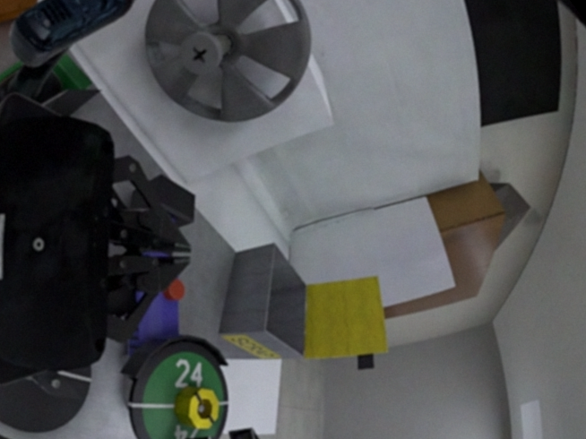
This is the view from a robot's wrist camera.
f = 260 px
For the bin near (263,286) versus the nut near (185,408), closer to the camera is the nut.
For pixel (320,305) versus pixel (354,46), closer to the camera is pixel (320,305).
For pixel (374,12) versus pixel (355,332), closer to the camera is pixel (355,332).
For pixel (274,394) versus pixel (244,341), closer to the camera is pixel (244,341).
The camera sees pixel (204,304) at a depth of 0.386 m.
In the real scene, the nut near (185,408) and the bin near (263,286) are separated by 0.285 m, point to point.
